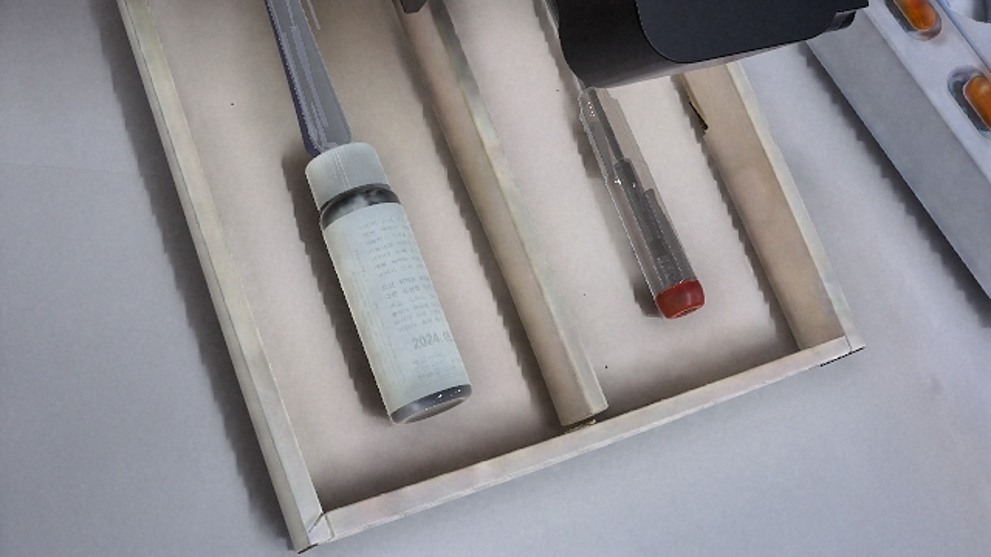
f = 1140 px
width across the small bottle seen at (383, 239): 2.3 cm
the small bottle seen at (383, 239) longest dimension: 6.6 cm
